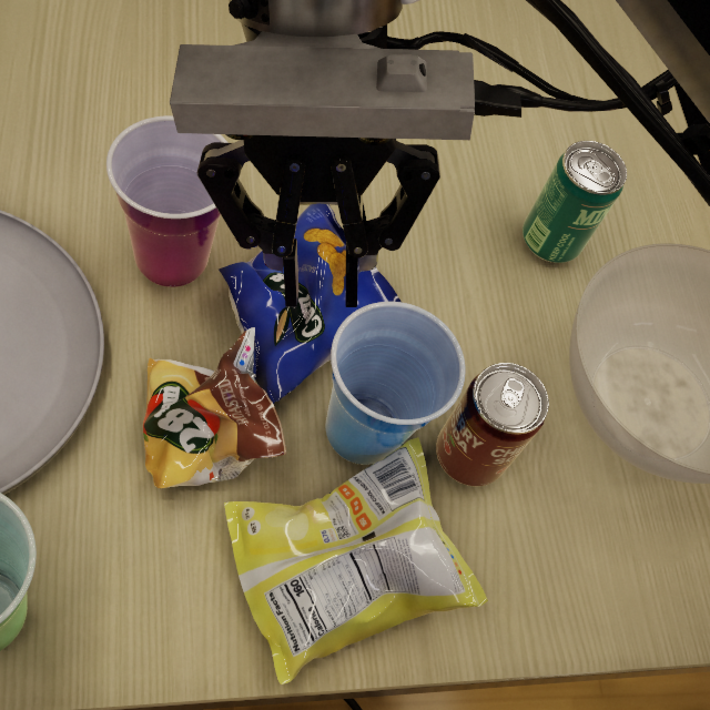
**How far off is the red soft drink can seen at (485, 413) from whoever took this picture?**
657 mm

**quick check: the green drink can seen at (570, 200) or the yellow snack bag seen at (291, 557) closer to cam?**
the yellow snack bag

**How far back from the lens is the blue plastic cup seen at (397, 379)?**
729 mm

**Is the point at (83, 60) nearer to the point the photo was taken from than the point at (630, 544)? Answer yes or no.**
no

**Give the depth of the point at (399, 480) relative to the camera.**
680 mm

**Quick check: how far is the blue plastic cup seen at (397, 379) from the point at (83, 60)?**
424 mm

